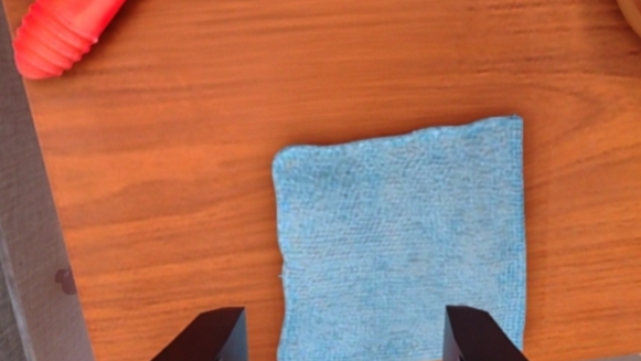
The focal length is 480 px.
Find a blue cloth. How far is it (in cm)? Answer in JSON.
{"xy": [375, 242], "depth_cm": 19.5}
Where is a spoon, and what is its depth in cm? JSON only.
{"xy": [84, 17], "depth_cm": 16.6}
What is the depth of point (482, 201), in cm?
19.3
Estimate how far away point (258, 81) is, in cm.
18.8
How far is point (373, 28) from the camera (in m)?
0.186
